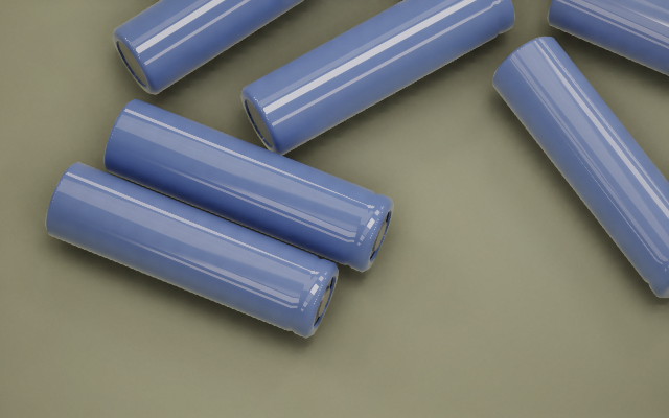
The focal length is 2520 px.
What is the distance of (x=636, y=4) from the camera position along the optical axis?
22.91 inches

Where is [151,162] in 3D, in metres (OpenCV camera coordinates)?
(-0.041, -0.010, 0.569)

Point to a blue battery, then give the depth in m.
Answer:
(267, 263), 0.557 m

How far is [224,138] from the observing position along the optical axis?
57.1 centimetres

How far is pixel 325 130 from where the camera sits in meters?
0.581

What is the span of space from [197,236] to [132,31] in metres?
0.053

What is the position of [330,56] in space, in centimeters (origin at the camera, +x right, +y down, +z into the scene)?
(-0.1, -3.5, 57.7)

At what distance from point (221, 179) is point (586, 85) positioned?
0.284 feet

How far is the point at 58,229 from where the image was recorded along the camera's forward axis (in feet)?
1.858

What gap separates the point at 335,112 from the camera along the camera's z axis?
57.7 centimetres

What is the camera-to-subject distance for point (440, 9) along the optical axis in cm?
58.1

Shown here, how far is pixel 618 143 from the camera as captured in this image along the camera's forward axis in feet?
1.866

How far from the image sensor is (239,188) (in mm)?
565

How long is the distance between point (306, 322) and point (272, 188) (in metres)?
0.032

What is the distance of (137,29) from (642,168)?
4.70 inches
